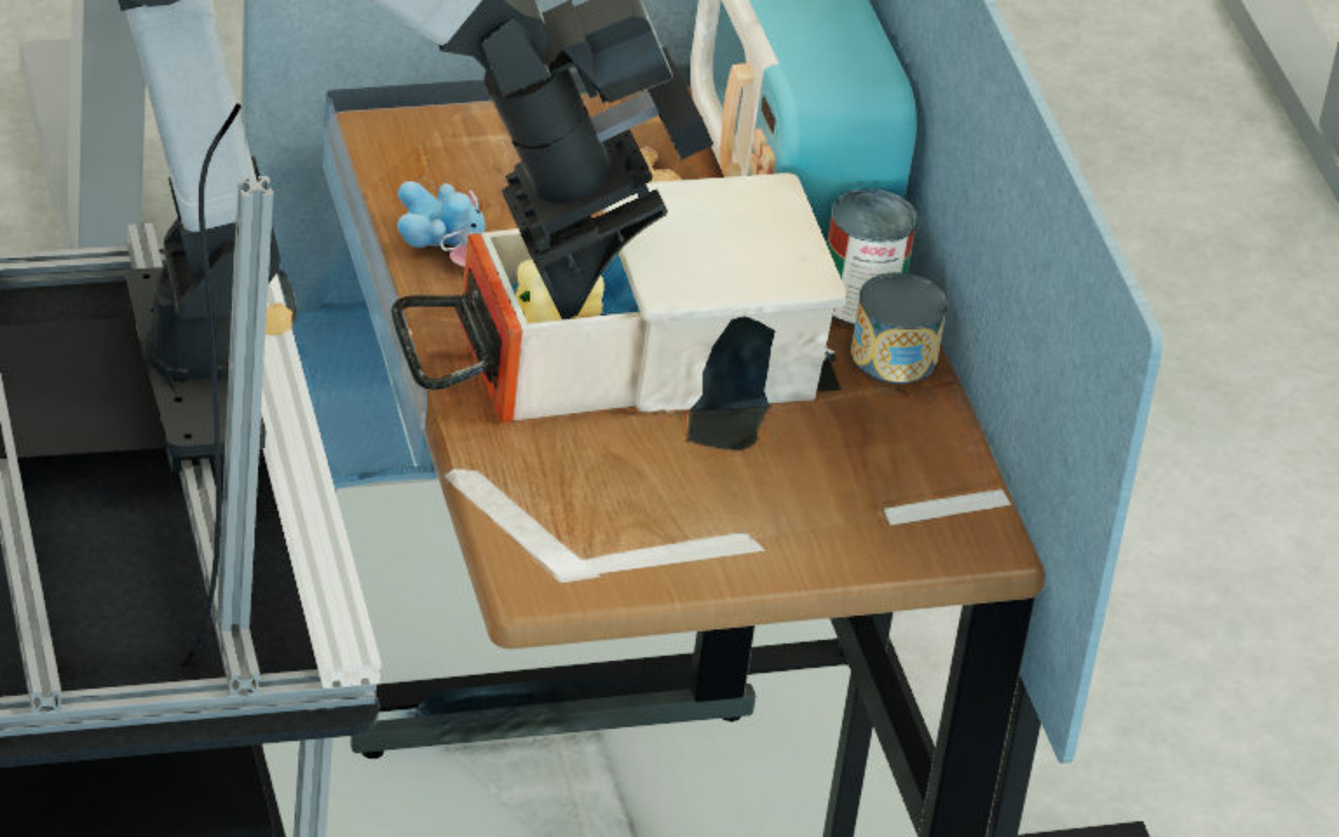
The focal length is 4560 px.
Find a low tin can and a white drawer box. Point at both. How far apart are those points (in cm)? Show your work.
Low tin can: at (883, 318), depth: about 329.6 cm
White drawer box: at (726, 255), depth: about 325.4 cm
Offset across the image: about 12.2 cm
Depth offset = 329.6 - 325.4 = 4.2 cm
Total distance = sqrt(offset across the image^2 + depth offset^2) = sqrt(12.2^2 + 4.2^2) = 12.9 cm
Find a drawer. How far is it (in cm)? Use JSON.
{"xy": [550, 372], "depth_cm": 322.7}
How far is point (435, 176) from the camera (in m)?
3.459
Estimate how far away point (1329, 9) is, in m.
4.950
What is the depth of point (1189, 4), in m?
4.931
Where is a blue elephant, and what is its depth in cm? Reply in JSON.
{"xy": [417, 225], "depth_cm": 335.9}
